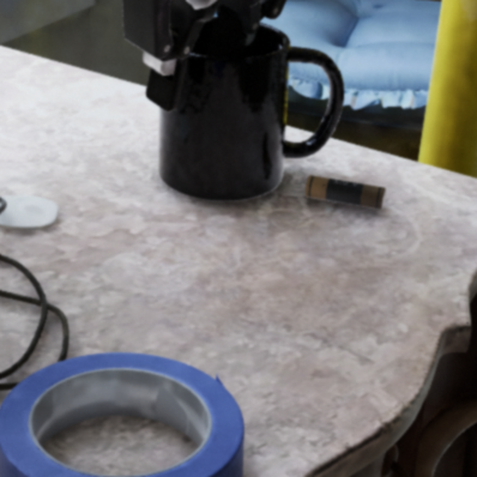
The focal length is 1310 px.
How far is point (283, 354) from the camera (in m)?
0.669
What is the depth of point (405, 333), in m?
0.690
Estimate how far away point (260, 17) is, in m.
0.791
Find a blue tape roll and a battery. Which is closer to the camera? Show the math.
Blue tape roll: at (24, 465), depth ≈ 54.1 cm
Battery: at (337, 192), depth ≈ 81.6 cm
Compare the depths: 54.1 < 81.6
Closer to the camera: blue tape roll
